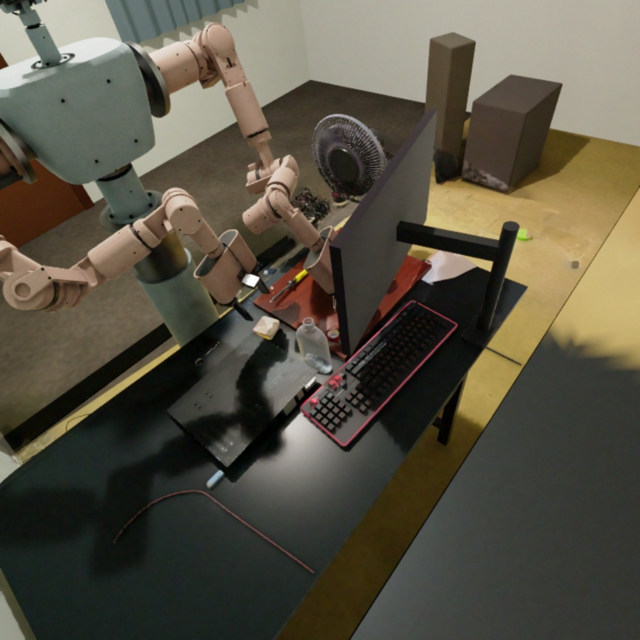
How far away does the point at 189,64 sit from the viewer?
3.387 ft

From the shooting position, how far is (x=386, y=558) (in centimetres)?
139.6

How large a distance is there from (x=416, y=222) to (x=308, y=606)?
4.087ft

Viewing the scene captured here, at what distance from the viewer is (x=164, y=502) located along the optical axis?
2.890 ft

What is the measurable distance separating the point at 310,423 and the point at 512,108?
2.224 m

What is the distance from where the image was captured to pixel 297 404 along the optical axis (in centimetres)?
99.5

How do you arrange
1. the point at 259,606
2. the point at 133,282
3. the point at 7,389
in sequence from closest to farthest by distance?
the point at 259,606, the point at 7,389, the point at 133,282

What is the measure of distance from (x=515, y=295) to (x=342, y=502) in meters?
0.722

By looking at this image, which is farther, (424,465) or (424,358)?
(424,465)

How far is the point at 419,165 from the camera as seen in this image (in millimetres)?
995

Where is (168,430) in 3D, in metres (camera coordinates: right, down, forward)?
(-0.363, 0.265, 0.991)

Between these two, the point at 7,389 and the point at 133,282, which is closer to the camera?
the point at 7,389

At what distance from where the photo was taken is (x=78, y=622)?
0.757 m

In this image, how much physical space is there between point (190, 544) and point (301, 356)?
487 millimetres

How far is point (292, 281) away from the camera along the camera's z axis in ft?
4.025

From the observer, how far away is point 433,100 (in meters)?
2.478

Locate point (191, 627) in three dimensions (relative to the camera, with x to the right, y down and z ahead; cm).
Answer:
(-22.8, 54.4, 73.1)
